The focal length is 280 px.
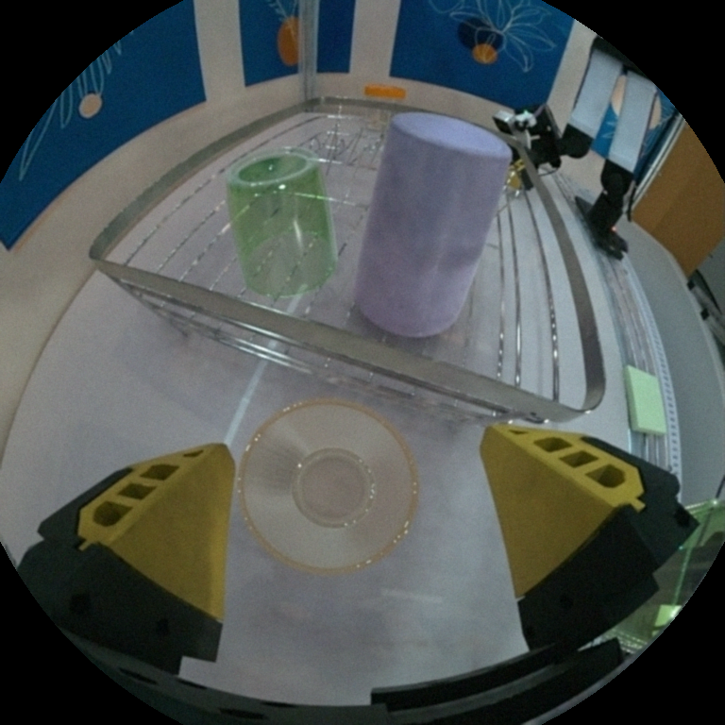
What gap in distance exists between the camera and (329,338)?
0.096 metres

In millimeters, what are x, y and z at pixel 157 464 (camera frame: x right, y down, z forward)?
(-63, 31, 65)

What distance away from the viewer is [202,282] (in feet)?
0.803

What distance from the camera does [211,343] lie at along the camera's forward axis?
0.215 meters

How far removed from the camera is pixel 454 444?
0.191 metres

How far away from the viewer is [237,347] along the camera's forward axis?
0.185 metres

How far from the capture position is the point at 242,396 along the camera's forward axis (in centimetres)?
19.6

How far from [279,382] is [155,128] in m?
0.467

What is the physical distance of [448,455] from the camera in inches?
7.37

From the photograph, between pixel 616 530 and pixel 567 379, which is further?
pixel 567 379

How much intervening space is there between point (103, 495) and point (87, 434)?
22.9cm

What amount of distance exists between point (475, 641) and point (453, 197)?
0.283 meters

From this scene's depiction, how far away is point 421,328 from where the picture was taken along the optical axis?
185mm

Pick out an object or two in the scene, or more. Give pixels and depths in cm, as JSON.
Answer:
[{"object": "metal wire dish rack", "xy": [401, 358], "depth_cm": 9.2}, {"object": "short green cup", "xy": [286, 205], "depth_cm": 13.9}, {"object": "purple cup", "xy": [454, 159], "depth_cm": 8.7}, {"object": "beige amber cup", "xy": [338, 507], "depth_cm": 16.2}]

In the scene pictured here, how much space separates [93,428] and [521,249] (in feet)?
1.718

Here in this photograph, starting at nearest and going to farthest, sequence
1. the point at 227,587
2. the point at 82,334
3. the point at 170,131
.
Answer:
the point at 227,587 → the point at 82,334 → the point at 170,131

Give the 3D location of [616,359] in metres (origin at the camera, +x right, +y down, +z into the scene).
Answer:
(0.312, -0.004, 0.241)

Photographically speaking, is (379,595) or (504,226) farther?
(504,226)
